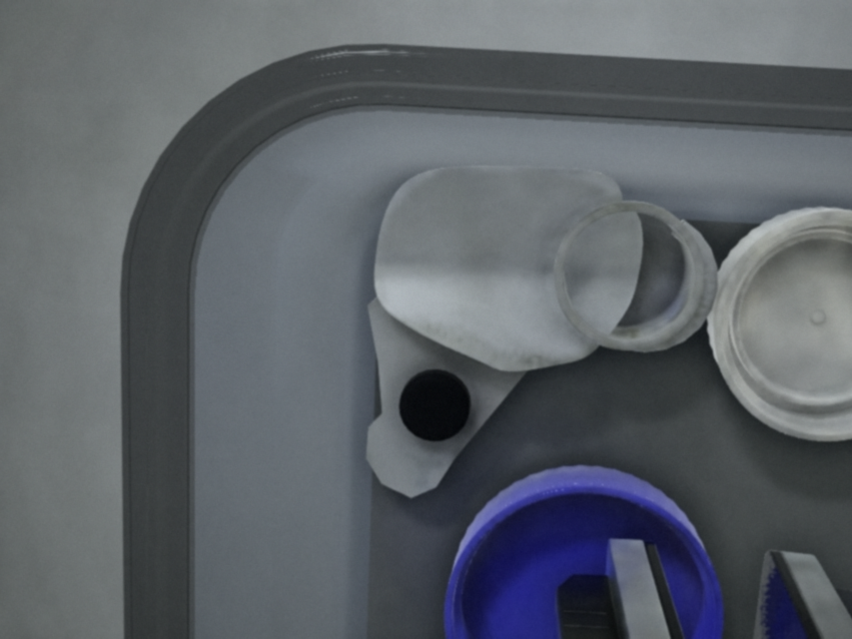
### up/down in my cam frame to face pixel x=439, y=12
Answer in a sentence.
Move the hand up.

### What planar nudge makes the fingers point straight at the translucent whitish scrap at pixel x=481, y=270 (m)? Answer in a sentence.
Move 0.031 metres left and 0.047 metres up.

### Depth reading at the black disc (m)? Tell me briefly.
Estimated at 0.161 metres.

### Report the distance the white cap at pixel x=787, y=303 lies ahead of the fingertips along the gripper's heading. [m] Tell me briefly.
0.013 metres along the approach axis.

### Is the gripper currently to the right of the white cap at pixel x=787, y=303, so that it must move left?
No

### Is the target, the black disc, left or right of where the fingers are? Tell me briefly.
Confirmed: left.

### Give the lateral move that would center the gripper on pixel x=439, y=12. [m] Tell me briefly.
Roughly 0.037 metres left for pixel x=439, y=12.

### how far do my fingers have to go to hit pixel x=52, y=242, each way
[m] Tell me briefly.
Estimate: 0.095 metres left, 0.050 metres up and 0.018 metres forward.

